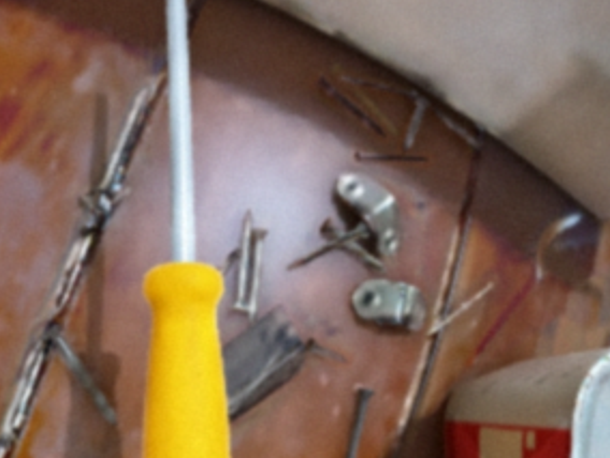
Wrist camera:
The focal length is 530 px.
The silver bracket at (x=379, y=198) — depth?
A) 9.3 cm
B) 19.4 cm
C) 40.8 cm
B) 19.4 cm
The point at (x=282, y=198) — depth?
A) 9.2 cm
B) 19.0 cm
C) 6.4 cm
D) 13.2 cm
B) 19.0 cm
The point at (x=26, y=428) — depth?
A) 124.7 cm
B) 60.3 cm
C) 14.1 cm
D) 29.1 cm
C) 14.1 cm
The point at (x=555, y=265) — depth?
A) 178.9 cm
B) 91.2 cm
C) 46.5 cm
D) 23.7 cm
D) 23.7 cm
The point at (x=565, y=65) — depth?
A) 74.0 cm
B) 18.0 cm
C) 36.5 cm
B) 18.0 cm
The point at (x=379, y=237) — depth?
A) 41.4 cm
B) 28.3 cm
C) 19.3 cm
C) 19.3 cm
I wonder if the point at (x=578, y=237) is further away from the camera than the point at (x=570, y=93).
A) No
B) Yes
B) Yes
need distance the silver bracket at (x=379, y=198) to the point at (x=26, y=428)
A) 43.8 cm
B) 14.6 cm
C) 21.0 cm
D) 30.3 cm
B) 14.6 cm
